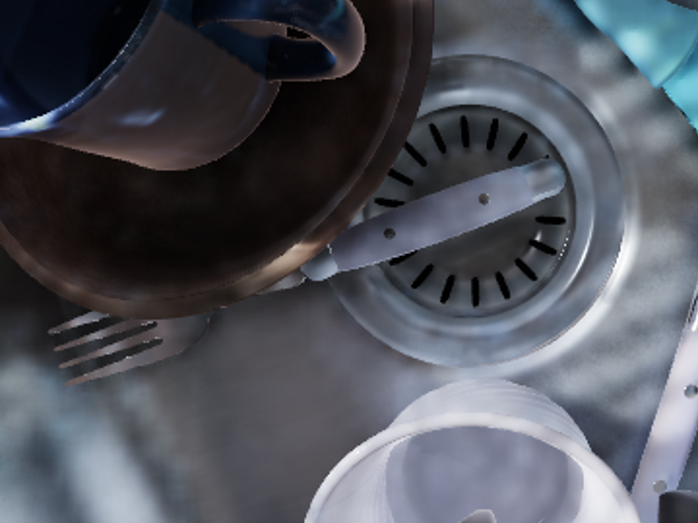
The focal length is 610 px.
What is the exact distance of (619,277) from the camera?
7.73 inches

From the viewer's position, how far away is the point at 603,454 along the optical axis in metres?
0.196

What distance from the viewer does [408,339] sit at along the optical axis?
0.216 meters

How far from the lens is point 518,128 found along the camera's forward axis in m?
0.218

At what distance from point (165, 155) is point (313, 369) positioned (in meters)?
0.092

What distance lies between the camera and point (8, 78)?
0.168 meters

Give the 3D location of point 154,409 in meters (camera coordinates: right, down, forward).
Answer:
(-0.078, 0.058, 0.230)

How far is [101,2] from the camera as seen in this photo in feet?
0.688

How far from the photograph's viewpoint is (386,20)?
0.645ft

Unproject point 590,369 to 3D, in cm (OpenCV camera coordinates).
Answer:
(8.3, 3.8, 19.8)

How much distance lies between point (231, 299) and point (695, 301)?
146 mm

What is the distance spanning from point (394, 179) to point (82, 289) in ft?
0.407

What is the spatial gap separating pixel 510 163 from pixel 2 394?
0.210 metres

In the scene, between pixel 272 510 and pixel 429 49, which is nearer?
pixel 429 49

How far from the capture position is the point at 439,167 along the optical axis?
238mm

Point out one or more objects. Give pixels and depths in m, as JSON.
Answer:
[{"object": "sink drain strainer", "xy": [563, 121], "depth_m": 0.201}, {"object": "utensil", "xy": [413, 223], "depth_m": 0.209}]

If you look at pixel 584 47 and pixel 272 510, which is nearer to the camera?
pixel 584 47

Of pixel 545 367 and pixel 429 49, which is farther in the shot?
pixel 545 367
